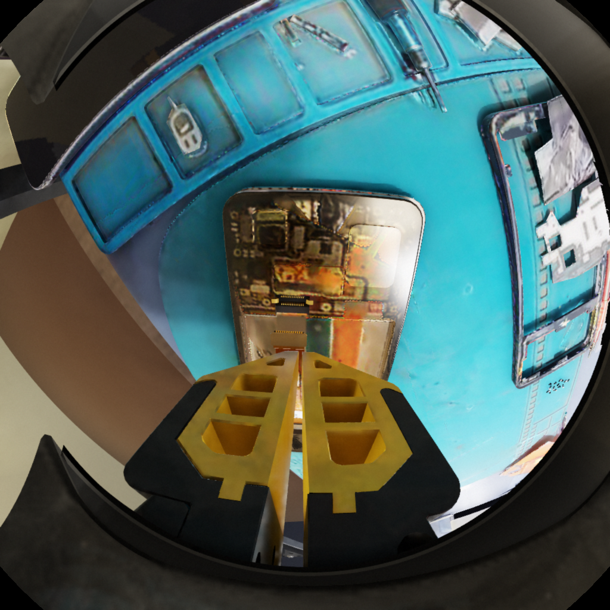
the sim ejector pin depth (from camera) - 8.1 cm.
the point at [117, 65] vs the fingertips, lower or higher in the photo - Higher.
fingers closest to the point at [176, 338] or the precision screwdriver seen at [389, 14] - The point at [176, 338].
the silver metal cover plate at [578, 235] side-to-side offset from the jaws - Right by 13.4 cm.
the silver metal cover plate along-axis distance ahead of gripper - 2.1 cm.
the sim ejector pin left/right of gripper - Left.
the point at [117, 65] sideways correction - Left by 6.8 cm.
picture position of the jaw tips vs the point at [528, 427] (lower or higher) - Higher.
